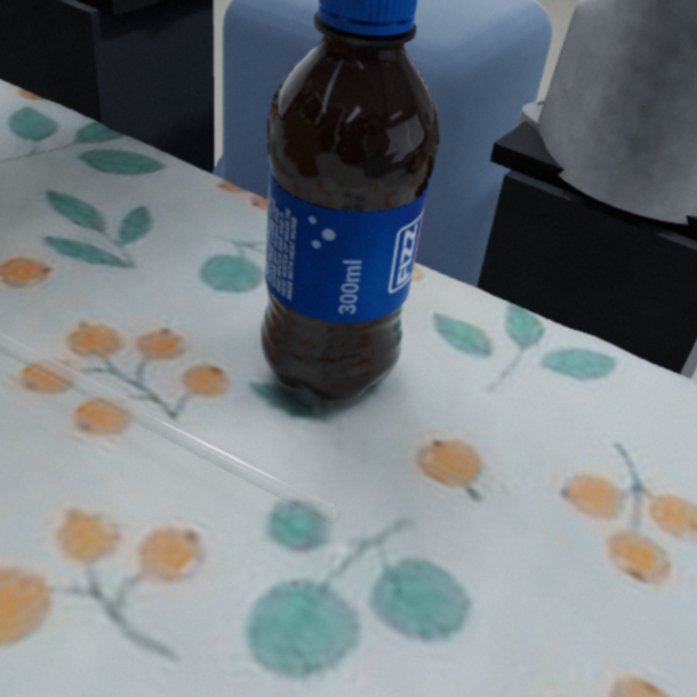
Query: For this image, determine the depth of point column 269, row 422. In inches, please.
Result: 12.7 inches
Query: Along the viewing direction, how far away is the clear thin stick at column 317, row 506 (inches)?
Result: 11.3 inches
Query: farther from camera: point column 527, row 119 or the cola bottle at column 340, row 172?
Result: point column 527, row 119
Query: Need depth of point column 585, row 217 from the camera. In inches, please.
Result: 19.4 inches
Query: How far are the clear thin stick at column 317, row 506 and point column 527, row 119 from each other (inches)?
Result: 13.9 inches
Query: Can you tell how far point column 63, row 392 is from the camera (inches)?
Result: 12.8 inches
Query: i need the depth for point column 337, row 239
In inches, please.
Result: 11.0 inches
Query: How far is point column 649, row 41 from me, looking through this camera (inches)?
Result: 17.4 inches
